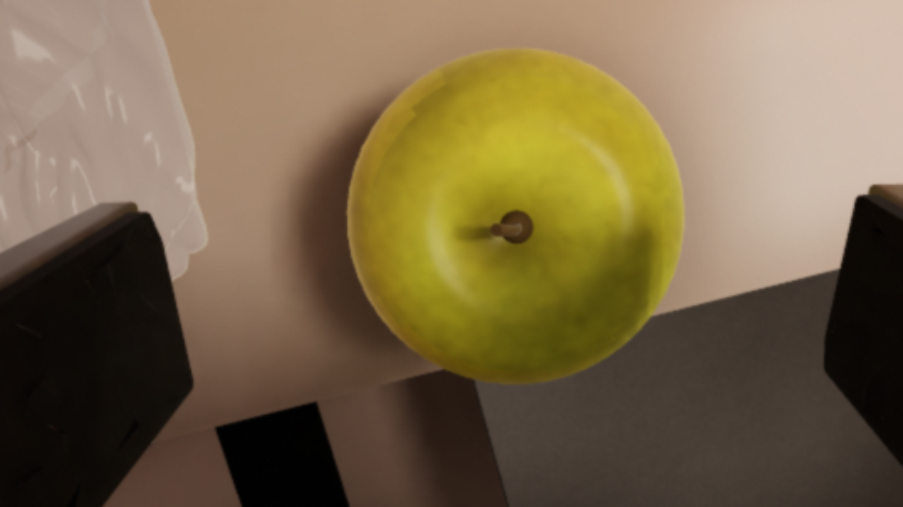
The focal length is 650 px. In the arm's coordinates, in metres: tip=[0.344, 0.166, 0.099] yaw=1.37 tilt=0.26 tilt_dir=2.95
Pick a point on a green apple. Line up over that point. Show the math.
Green apple: pixel (492, 180)
Spot straight below the gripper: (509, 255)
Offset right in the image ≈ -0.003 m
Offset up in the image ≈ 0.013 m
Image right, in the arm's axes = (cos(yaw), sin(yaw)) = (cos(1.37), sin(1.37)) = (0.199, 0.980)
Image up, in the arm's axes = (-sin(yaw), cos(yaw)) = (-0.980, 0.199)
Move = offset right × image right + offset up × image up = -0.003 × (0.199, 0.980) + 0.013 × (-0.980, 0.199) = (-0.013, 0.000) m
Target = tip + move = (0.344, 0.166) + (-0.013, 0.000) = (0.331, 0.166) m
Distance to move = √((-0.013)² + 0.000²) = 0.013 m
Lined up already (within 0.02 m)? 0.013 < 0.02, so yes
